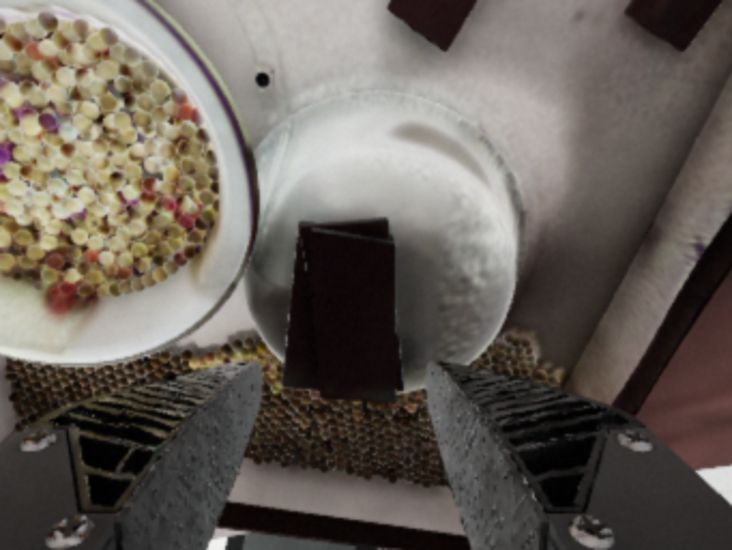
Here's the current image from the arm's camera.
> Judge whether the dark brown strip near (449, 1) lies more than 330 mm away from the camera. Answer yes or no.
No
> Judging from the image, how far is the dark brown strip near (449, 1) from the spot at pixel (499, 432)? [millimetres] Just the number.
120
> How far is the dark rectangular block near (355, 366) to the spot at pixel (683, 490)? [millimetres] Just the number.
87
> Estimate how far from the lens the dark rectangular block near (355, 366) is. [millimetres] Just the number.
138
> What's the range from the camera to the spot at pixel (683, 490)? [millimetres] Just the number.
63
